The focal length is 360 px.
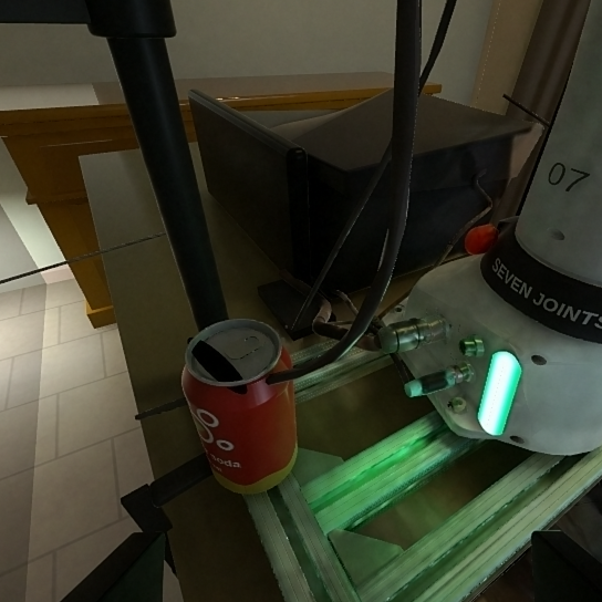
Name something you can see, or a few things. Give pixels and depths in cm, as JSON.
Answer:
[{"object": "red soda can", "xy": [239, 367], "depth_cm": 20.3}]

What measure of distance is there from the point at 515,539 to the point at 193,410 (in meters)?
0.226

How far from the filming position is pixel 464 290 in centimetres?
27.9

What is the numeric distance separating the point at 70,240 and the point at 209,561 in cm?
154.7

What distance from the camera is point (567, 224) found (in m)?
0.190

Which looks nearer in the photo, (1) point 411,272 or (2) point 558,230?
(2) point 558,230

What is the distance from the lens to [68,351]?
64.10 inches

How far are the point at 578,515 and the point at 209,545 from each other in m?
0.710

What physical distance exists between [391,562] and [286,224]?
37.2 centimetres

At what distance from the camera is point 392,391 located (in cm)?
37.2

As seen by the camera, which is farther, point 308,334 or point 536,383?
point 308,334

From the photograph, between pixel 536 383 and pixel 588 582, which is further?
pixel 536 383

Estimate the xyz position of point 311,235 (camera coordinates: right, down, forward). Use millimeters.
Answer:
(19, -87, 502)

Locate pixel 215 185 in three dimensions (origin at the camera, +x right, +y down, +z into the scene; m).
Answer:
(-0.157, -0.219, 0.737)

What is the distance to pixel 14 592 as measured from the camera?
93.6cm

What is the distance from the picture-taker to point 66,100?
136.2 centimetres

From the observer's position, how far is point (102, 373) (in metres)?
1.515

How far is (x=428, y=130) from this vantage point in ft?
1.533
